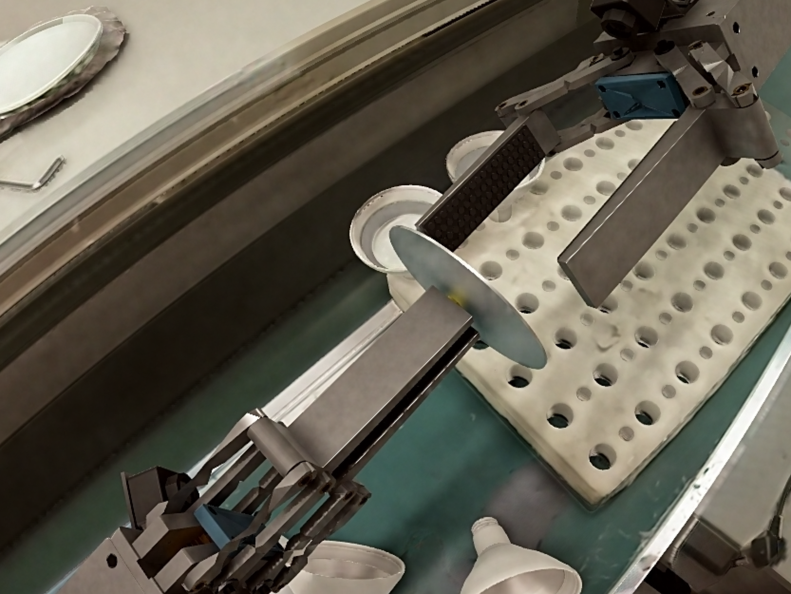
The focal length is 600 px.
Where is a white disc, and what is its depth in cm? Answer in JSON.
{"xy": [52, 56], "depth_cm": 36.7}
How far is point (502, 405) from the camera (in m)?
0.61
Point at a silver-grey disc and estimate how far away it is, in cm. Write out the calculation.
Pixel: (438, 271)
Edges: (392, 227), (544, 365)
Apparent size = sqrt((544 - 392)**2 + (365 - 227)**2) = 205 px
Actual size ~ 7.6 cm
Distance from the camera = focal length * actual size / apparent size = 600 * 7.6 / 205 = 22.2 cm
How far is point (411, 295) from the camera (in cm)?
69.7
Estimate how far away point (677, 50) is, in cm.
23.6
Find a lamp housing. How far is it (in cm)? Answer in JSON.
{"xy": [544, 587], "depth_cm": 50.8}
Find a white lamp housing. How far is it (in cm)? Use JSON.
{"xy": [340, 593], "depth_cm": 44.0}
